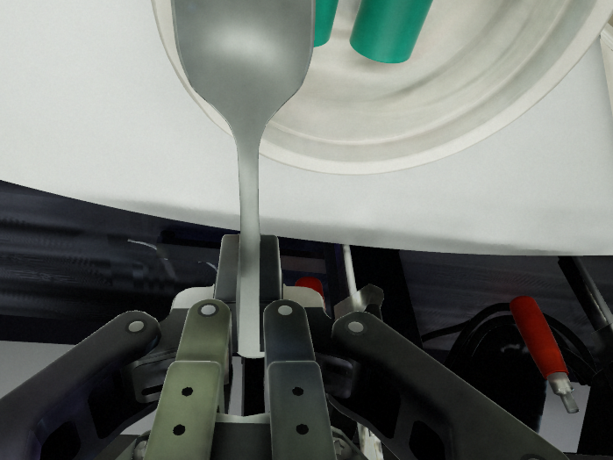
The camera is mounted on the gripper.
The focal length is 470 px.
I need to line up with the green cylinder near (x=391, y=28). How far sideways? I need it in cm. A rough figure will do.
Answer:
Right by 6 cm
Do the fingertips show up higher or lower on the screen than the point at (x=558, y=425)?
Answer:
Higher
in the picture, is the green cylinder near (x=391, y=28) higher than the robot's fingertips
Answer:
Yes
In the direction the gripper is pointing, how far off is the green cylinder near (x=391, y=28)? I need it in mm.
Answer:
59 mm
